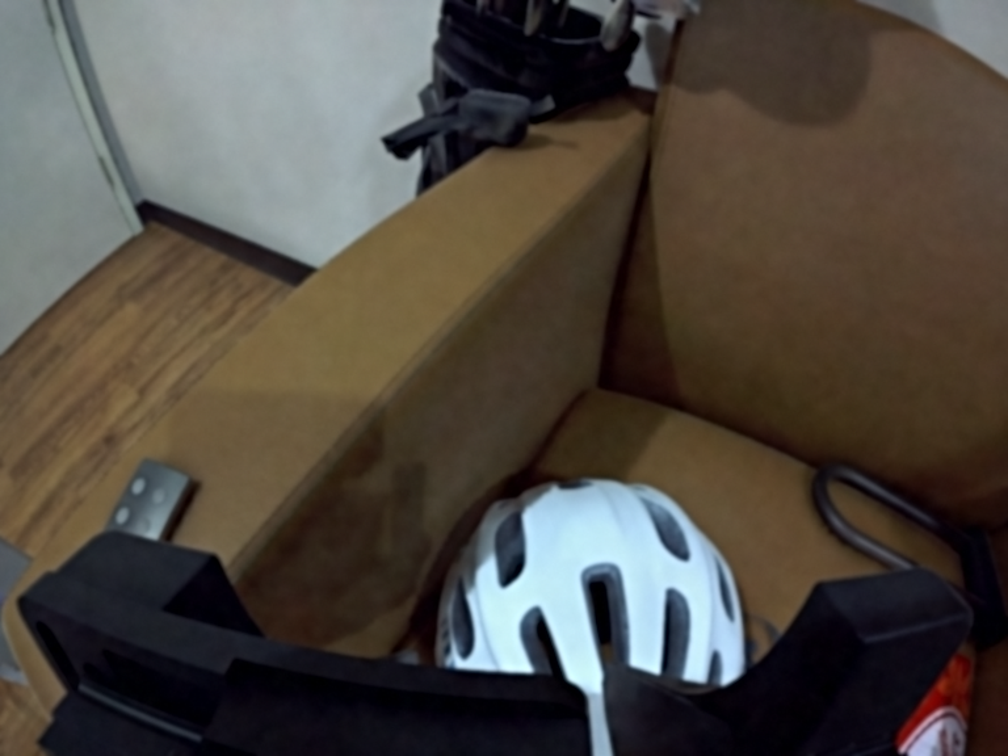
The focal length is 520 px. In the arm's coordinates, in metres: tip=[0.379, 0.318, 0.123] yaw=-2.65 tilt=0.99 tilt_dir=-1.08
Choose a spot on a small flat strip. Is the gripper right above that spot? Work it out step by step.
Small flat strip: pixel (143, 496)
Where the gripper would land: (508, 698)
Error right in the image ≈ -0.154 m
Error up in the image ≈ 0.043 m
Image right, in the arm's axes = (cos(yaw), sin(yaw)) = (cos(-2.65), sin(-2.65)) = (-0.882, -0.472)
Image up, in the arm's axes = (-sin(yaw), cos(yaw)) = (0.472, -0.882)
Move = error right * image right + error up * image up = -0.154 * (-0.882, -0.472) + 0.043 * (0.472, -0.882) = (0.156, 0.035) m
New position = tip + move = (0.379, 0.318) + (0.156, 0.035) = (0.535, 0.353) m
Distance to move = sqrt(0.156^2 + 0.035^2) = 0.160 m
Lined up (within 0.02 m)? 0.160 >= 0.02, so no
